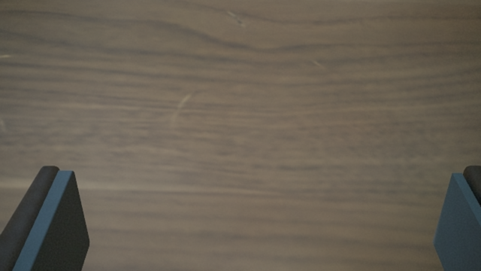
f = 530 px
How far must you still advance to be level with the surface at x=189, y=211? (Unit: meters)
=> approx. 0.056 m
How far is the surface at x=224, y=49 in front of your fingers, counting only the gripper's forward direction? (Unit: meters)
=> approx. 0.129 m
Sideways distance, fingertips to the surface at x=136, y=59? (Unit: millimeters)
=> 50 mm left
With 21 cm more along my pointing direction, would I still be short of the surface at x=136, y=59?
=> no
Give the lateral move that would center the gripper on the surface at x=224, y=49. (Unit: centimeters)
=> 1.2 cm left
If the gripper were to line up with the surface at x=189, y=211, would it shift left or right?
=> left
